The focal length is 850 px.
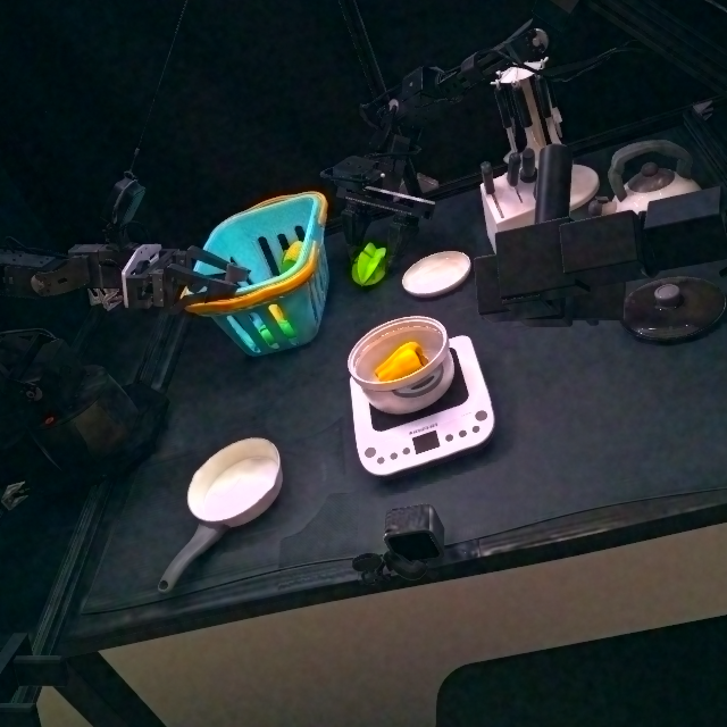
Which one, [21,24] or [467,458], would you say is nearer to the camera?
[467,458]

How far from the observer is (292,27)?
4.101 ft

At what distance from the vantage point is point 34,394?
1.050 m

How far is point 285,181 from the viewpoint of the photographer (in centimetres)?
139.7

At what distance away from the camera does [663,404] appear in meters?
0.856

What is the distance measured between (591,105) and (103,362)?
86.7 centimetres

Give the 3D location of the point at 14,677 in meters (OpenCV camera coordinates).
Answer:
(-0.256, 0.230, 0.621)

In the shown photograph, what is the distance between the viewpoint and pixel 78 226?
4.786 feet

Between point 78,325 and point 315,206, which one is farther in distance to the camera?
point 78,325

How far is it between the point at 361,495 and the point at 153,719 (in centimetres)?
57.4

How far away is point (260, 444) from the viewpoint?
0.984 meters

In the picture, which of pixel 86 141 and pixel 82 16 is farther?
pixel 86 141

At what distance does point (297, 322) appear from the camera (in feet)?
3.760

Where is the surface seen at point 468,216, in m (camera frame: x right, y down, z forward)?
(0.162, -0.227, 1.309)

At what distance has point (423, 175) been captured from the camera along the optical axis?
54.31 inches

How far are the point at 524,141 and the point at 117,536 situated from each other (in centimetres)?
85.3

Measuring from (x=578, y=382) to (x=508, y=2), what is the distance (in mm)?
616

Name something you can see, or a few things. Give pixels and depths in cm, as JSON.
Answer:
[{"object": "pot lid", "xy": [653, 309], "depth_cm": 95.3}, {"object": "round shallow dish", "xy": [428, 274], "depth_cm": 121.1}, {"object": "teal basket", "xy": [280, 217], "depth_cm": 128.0}, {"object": "white frying pan", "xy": [255, 482], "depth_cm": 98.1}, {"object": "green toy", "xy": [370, 276], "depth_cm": 122.9}, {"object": "white pot", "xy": [384, 340], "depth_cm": 98.8}]
